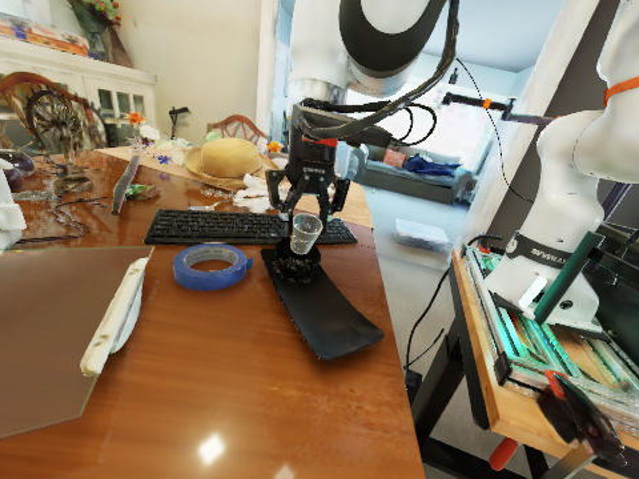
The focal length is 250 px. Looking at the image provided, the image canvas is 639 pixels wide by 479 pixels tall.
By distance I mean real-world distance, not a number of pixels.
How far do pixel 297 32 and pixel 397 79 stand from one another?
0.146m

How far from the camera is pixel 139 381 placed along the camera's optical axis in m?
0.275

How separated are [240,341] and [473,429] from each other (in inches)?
47.38

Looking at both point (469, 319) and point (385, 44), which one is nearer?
point (385, 44)

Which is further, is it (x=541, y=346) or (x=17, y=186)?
(x=17, y=186)

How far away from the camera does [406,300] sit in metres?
1.722

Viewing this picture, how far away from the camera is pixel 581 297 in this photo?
0.429m

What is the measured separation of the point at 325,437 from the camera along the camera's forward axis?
0.242 metres

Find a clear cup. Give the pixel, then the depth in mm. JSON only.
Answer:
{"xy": [304, 221], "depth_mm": 450}

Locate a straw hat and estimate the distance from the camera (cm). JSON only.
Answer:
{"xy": [240, 152], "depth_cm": 84.5}

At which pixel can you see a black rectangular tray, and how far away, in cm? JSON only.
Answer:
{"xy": [325, 316], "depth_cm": 37.8}

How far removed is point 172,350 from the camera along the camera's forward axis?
310 mm

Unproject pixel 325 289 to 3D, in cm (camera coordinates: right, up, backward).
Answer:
(1.6, -8.7, -43.3)

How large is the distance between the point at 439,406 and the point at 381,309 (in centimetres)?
47.7

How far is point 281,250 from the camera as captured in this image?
0.472m

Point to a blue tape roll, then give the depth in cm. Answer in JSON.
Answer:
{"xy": [237, 269], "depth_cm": 42.5}

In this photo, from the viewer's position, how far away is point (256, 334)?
1.129 ft

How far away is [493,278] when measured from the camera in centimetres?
52.5

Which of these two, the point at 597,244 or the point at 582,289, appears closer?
the point at 597,244

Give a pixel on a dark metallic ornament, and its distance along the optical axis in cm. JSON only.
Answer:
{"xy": [68, 180], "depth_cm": 64.4}

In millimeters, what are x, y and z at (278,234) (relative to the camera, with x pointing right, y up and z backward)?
(-84, 10, -588)

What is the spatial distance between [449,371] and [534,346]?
0.803 ft
